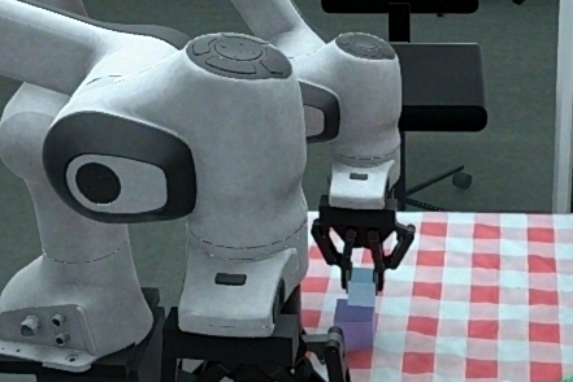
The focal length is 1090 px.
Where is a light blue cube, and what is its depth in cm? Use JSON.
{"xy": [367, 292], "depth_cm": 139.5}
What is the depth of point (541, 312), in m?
1.494
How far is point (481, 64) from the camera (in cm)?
289.2
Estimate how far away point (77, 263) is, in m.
1.371
